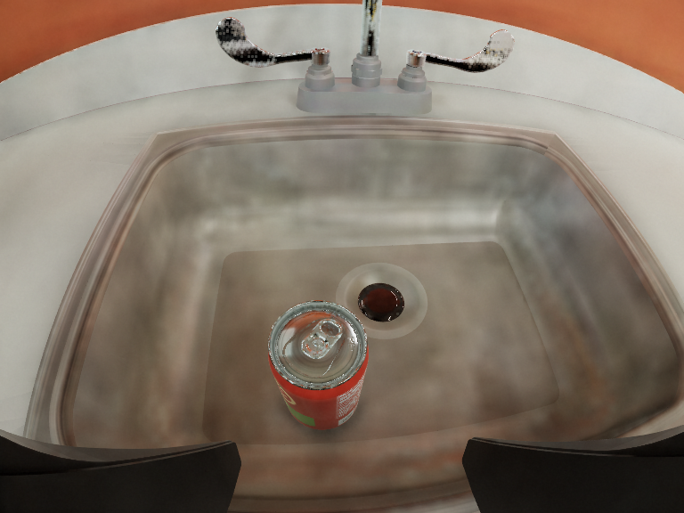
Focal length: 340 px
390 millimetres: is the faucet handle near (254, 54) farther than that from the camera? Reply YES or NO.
NO
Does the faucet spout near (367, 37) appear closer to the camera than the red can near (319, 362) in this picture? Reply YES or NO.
NO
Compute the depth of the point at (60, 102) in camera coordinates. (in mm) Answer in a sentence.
It's roughly 360 millimetres from the lens.
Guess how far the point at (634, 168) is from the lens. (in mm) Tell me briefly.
319 millimetres.
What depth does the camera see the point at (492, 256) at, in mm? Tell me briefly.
Around 360 millimetres.
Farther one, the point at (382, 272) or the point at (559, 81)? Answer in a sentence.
The point at (559, 81) is farther.
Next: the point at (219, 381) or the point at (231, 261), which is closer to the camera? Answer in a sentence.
It's the point at (219, 381).
